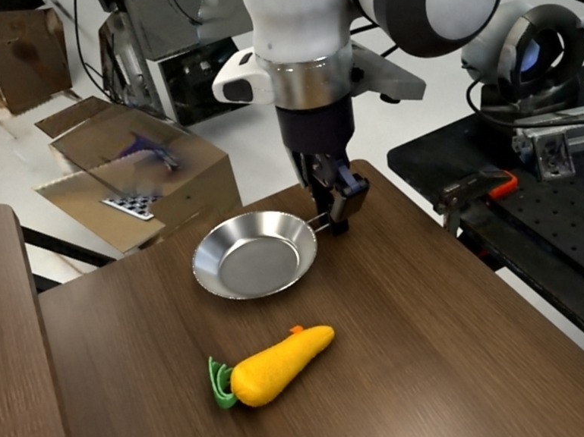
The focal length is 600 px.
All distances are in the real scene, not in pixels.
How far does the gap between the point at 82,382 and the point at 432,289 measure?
357 millimetres

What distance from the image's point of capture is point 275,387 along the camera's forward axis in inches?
20.39

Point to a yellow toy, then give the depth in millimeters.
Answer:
(262,375), 511 millimeters

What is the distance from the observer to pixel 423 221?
0.681m

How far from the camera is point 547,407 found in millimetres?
483

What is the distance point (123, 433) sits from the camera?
535 mm

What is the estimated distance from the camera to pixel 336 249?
2.195 feet

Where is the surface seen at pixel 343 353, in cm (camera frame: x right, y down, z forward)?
(4.9, 12.8, 55.9)

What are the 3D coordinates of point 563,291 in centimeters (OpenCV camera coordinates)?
(26.3, 7.1, 56.2)

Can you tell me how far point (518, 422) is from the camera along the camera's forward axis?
47.7 cm

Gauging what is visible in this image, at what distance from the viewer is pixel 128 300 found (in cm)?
66.3

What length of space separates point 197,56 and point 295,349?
1.626 m

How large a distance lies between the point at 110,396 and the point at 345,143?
328 millimetres

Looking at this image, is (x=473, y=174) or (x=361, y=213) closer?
(x=473, y=174)

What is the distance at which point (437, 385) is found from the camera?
1.693 ft

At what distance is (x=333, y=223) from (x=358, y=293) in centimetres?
9.0

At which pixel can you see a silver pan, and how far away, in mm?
[225, 267], 672 mm

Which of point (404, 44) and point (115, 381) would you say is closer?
point (404, 44)

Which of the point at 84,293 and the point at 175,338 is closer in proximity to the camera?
the point at 175,338
